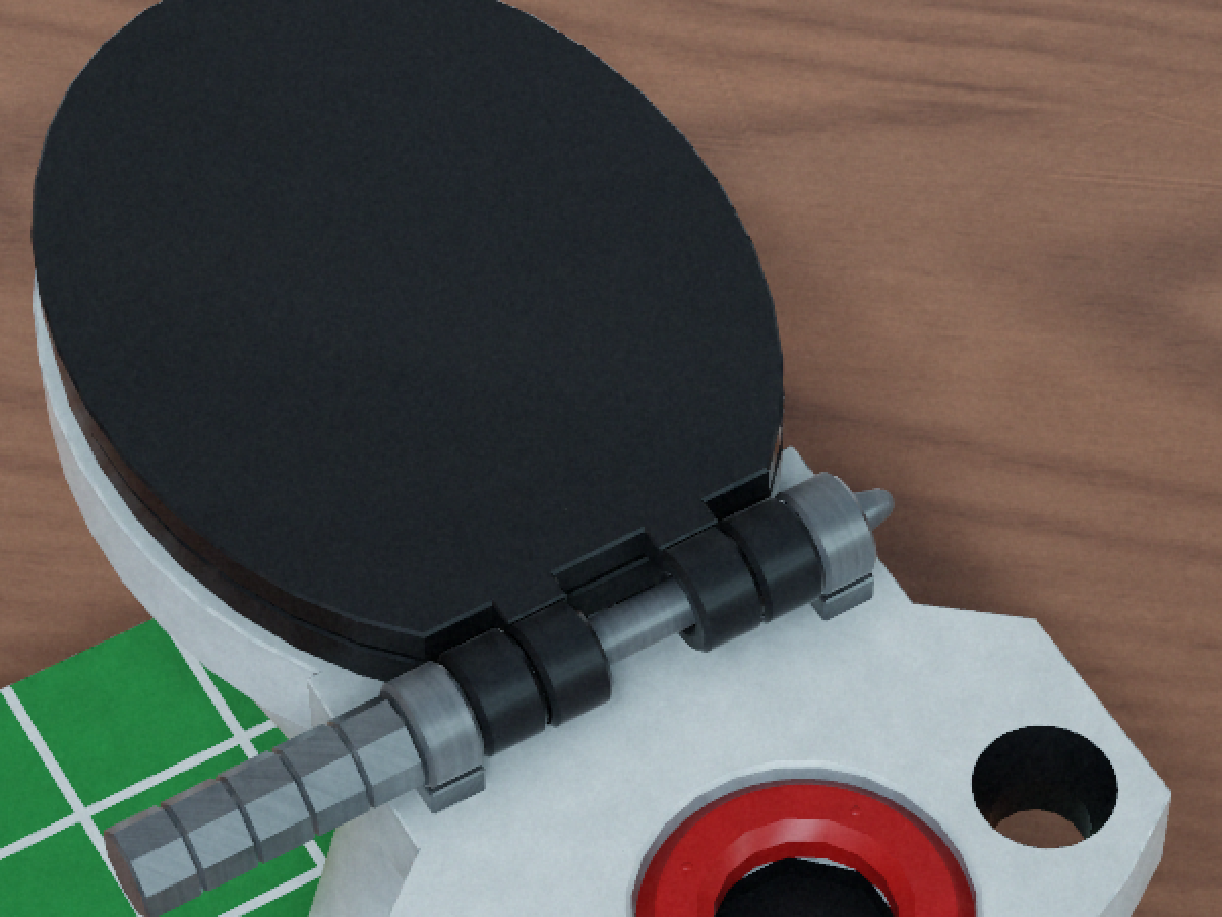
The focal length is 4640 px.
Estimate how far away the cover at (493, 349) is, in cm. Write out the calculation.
Real size ≈ 10.1 cm
Edges: (40, 154), (774, 471)
Apparent size = √((774 - 40)² + (471 - 154)²) = 800 px
Distance from the camera = focal length × real size / apparent size = 4640 × 10.1 / 800 = 58.6 cm
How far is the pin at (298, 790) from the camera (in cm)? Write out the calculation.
Real size ≈ 3.6 cm
Edges: (118, 879), (412, 734)
Apparent size = √((412 - 118)² + (879 - 734)²) = 328 px
Distance from the camera = focal length × real size / apparent size = 4640 × 3.6 / 328 = 50.9 cm
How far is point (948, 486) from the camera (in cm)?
75.8
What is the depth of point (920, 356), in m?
0.775
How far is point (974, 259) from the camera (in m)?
0.788
